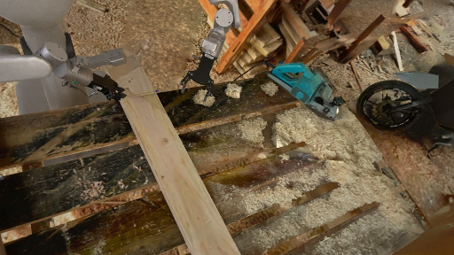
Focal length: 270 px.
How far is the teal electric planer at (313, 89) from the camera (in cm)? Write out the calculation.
Actual span ≈ 36.7 cm
Opposite edges: (277, 63), (339, 108)
Span in pixels = √((339 − 277)² + (108 − 63)²) = 77 px
Depth = focal length × actual span / span in pixels = 270 × 36.7 / 77 = 128.7 cm
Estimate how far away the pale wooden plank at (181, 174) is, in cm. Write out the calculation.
Actual span ≈ 13.4 cm
Opposite edges: (159, 187), (195, 168)
Span in pixels = √((195 − 159)² + (187 − 168)²) = 41 px
Depth = focal length × actual span / span in pixels = 270 × 13.4 / 41 = 88.2 cm
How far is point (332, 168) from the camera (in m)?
1.158
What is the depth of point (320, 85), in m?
1.305
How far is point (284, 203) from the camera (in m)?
1.018
